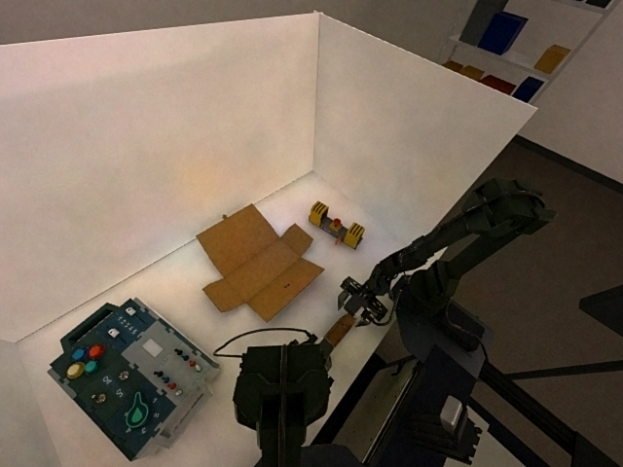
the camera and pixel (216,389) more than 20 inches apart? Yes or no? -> Yes.
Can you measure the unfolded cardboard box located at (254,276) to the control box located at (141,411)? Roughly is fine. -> The control box located at (141,411) lies at a distance from the unfolded cardboard box located at (254,276) of about 17 inches.
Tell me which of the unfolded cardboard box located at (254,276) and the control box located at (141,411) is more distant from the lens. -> Out of the unfolded cardboard box located at (254,276) and the control box located at (141,411), the one further from the camera is the unfolded cardboard box.
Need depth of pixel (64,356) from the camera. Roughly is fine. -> From the lens, pixel (64,356) is about 23 inches away.
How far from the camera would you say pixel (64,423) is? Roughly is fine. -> Pixel (64,423) is at a depth of 23 inches.
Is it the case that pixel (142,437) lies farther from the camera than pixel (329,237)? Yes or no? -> No.
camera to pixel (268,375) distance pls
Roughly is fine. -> In this image, the depth of pixel (268,375) is roughly 10 inches.
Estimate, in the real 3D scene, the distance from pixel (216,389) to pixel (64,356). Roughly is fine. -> distance from pixel (216,389) to pixel (64,356) is roughly 14 inches
